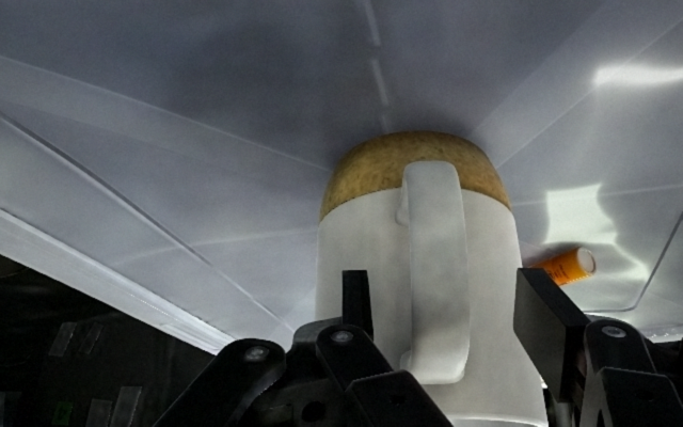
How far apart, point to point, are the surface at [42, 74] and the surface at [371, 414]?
17.6 cm
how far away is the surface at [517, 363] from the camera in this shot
19.1 cm
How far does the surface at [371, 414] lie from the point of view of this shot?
9.2 cm
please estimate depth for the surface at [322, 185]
27.5 cm
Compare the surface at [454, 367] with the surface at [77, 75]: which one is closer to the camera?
the surface at [454, 367]
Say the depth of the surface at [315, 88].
21.2 cm
